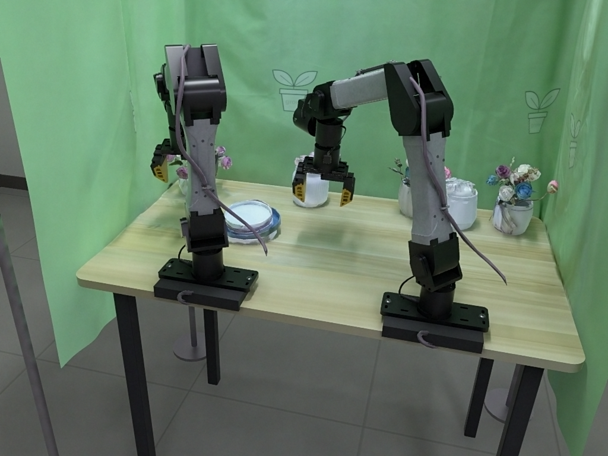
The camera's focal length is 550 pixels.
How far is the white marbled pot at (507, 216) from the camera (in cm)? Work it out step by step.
Actual size ≈ 15.0 cm
Opposite edges: (490, 175), (533, 210)
Size in the image = √((533 - 490)² + (210 - 175)²) = 55 px
Depth = focal length × actual size / size in the image = 550 × 15.0 / 55 = 150.0 cm
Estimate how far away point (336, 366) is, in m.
2.039
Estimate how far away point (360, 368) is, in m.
2.032
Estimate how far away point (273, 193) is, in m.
1.586
